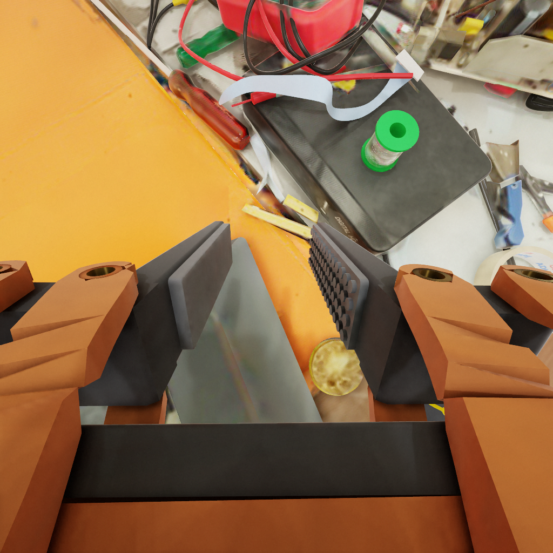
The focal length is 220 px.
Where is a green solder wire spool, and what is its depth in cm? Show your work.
Position in the image: (386, 136)
Edges: (375, 128), (402, 153)
Apparent size = sqrt((402 - 375)^2 + (153 - 128)^2) = 37 px
Physical size ≈ 3.1 cm
Distance from the camera = focal length * physical size / apparent size = 220 * 3.1 / 37 = 18.4 cm
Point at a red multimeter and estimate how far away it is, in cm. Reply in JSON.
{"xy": [288, 21], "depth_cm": 18.5}
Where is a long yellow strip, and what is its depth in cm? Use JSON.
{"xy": [301, 233], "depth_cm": 22.8}
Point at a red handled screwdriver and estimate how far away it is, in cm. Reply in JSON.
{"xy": [212, 110], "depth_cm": 22.3}
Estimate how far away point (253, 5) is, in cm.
18.7
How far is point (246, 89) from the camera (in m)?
0.181
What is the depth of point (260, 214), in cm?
22.9
